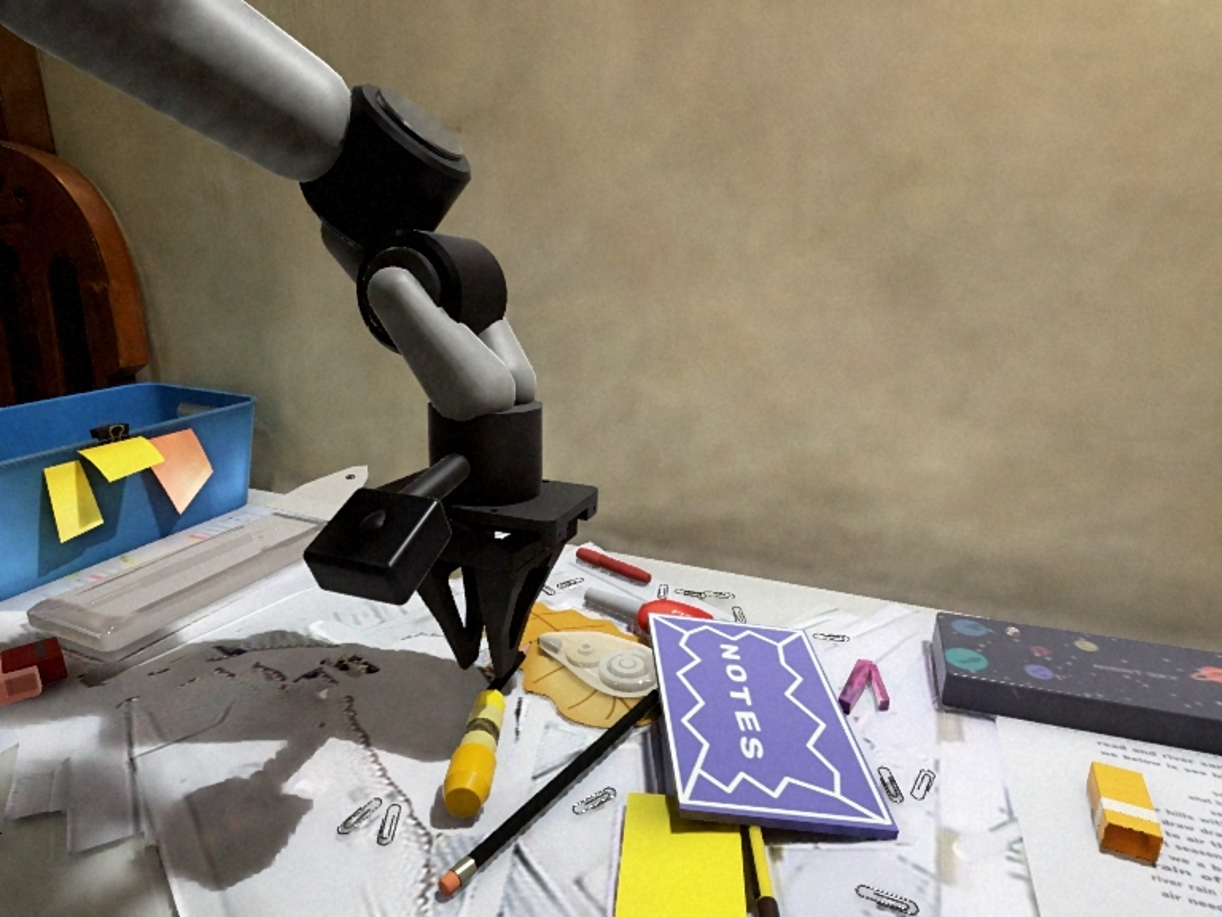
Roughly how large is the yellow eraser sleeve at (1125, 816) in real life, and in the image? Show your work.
Real size: about 4.1 cm
Edges: (1115, 765), (1134, 856)
Size in pixels = sqrt((1134 - 1115)^2 + (856 - 765)^2) = 93 px
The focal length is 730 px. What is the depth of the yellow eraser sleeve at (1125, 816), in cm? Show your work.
Distance from the camera = focal length * real size / size in pixels = 730 * 4.1 / 93 = 32.2 cm
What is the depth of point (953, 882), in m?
0.29
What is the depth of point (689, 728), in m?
0.35
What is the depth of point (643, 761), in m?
0.35
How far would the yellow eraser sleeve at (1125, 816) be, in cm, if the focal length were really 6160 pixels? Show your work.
Distance from the camera = focal length * real size / size in pixels = 6160 * 4.1 / 93 = 271.6 cm
